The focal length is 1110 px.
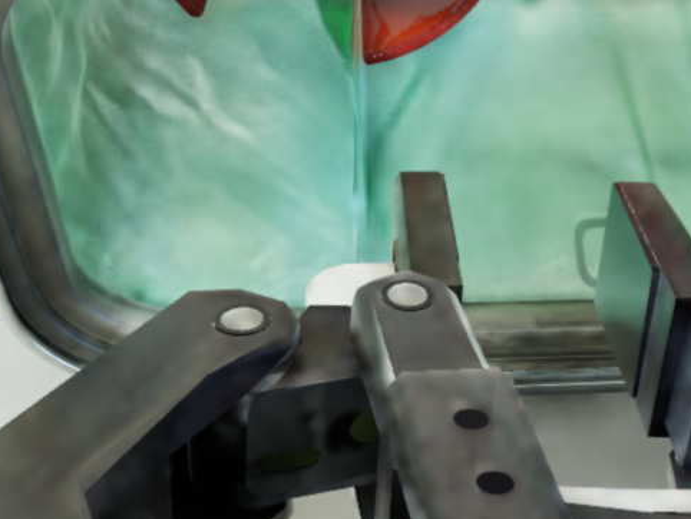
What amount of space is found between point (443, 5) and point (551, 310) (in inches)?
3.71

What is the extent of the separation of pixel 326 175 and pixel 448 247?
0.121m

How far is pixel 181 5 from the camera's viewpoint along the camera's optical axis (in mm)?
284

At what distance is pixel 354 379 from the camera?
0.390 ft

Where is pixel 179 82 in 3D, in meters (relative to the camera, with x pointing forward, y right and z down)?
(0.276, -0.040, -0.043)

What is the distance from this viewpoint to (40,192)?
0.667 feet

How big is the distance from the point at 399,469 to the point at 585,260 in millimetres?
171

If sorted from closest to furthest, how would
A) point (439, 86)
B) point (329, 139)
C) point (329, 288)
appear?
1. point (329, 288)
2. point (329, 139)
3. point (439, 86)

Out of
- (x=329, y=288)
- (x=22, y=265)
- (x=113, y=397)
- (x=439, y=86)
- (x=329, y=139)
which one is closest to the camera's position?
(x=113, y=397)

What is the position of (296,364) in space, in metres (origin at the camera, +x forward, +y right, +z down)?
(0.121, -0.005, 0.011)

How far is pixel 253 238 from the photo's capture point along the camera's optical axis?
0.255 m

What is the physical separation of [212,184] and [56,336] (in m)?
0.053

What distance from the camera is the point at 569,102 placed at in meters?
0.286

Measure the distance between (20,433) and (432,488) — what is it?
3.7cm

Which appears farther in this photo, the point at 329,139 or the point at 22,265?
the point at 329,139

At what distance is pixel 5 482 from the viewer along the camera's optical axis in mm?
93

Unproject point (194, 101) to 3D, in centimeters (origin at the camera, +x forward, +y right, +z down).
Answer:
(27.3, -3.7, -3.8)

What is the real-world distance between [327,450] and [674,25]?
0.734 ft

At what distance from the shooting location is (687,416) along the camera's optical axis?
0.133 m

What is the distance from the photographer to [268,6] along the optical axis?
28.1cm

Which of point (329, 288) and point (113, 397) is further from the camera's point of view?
point (329, 288)

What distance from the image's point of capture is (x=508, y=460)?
0.294 feet

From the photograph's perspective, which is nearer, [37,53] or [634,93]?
[37,53]
